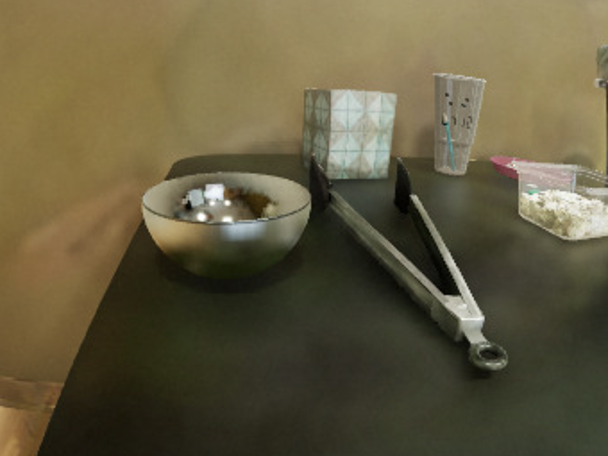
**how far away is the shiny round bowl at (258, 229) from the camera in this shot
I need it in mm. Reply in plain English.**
The depth is 226 mm.

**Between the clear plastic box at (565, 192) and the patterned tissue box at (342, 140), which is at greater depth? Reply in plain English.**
It's the patterned tissue box.

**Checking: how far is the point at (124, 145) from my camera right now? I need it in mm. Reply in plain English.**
Maybe 675 mm.

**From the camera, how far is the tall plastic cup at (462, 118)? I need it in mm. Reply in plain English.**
Looks like 604 mm.

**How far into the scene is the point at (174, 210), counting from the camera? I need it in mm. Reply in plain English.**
Roughly 305 mm.

